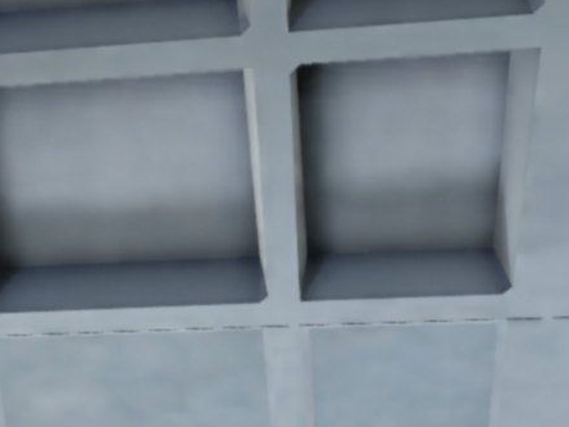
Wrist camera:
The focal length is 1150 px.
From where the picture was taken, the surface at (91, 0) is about 71 mm away.
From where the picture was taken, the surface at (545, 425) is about 87 mm away.
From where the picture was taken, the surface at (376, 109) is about 77 mm away.
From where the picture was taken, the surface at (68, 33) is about 69 mm away.
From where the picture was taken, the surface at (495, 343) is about 83 mm away.
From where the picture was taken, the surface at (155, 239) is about 83 mm away.
